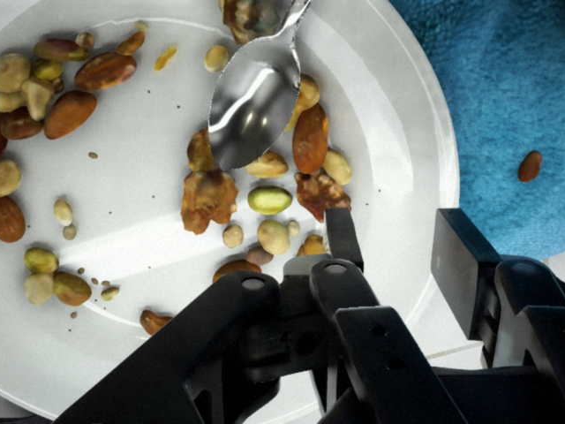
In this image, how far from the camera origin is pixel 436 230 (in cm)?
16.7

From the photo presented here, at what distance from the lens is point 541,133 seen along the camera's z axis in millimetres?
210

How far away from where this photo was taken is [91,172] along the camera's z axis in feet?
0.70

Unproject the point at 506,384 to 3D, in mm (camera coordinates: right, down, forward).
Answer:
(37, 28, 93)

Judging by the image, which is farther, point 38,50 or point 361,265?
point 38,50

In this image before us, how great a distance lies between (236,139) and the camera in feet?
0.67

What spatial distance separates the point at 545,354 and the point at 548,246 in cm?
15.3

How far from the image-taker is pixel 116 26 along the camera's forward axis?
194 millimetres

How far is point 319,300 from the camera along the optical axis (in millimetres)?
114

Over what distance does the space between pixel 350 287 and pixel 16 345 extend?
17.0 cm

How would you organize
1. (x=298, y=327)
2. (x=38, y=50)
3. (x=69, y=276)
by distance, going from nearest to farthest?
(x=298, y=327) < (x=38, y=50) < (x=69, y=276)

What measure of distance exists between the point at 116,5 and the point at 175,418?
0.15 metres

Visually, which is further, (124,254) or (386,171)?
(124,254)

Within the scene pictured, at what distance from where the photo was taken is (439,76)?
0.20 metres

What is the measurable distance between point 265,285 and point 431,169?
0.324 ft

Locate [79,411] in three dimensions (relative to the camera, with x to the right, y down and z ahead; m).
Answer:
(-0.030, 0.029, 0.084)

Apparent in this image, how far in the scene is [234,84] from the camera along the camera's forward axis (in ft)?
0.64
